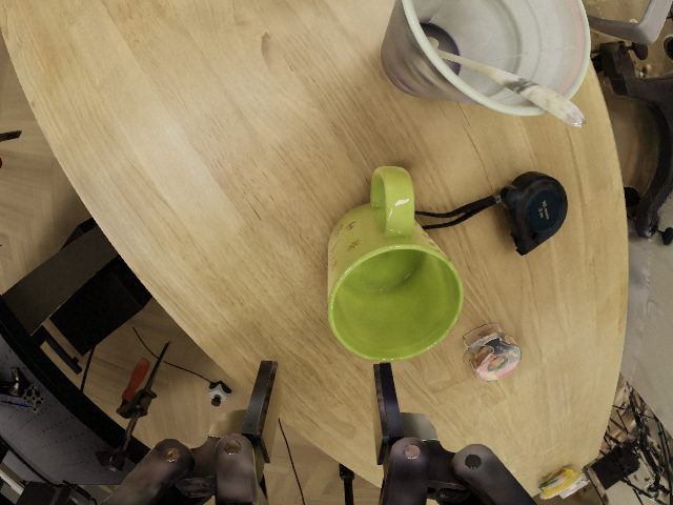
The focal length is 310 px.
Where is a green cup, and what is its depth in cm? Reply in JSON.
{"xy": [367, 303], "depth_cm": 26.0}
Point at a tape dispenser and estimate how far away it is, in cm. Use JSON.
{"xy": [510, 352], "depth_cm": 30.7}
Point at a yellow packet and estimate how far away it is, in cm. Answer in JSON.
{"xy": [548, 490], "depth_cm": 54.3}
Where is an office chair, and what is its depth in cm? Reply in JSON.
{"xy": [608, 27], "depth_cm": 28.7}
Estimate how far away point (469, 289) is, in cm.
29.0
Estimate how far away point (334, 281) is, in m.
0.177
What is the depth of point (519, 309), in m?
0.305
